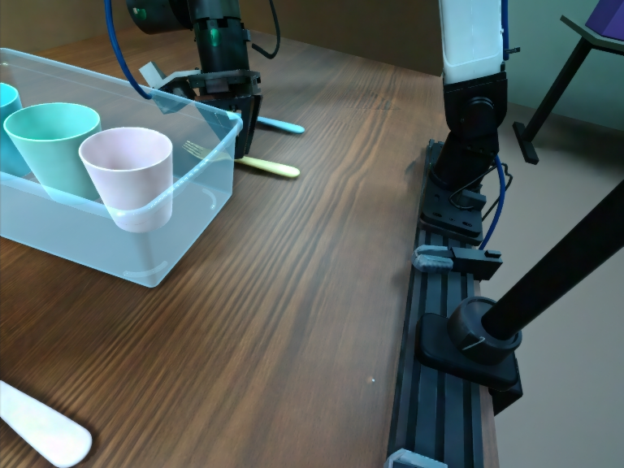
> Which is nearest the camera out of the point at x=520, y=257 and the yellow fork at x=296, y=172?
Of the point at x=520, y=257 and the yellow fork at x=296, y=172, the one in front from the camera's view is the yellow fork at x=296, y=172.
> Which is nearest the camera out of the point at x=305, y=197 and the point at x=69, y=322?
Of the point at x=305, y=197 and the point at x=69, y=322, the one in front from the camera's view is the point at x=69, y=322.
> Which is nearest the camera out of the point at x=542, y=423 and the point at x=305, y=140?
Of the point at x=542, y=423 and the point at x=305, y=140, the one in front from the camera's view is the point at x=305, y=140.
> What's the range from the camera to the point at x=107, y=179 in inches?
The distance from the camera to the point at x=107, y=179 is 11.6 in.
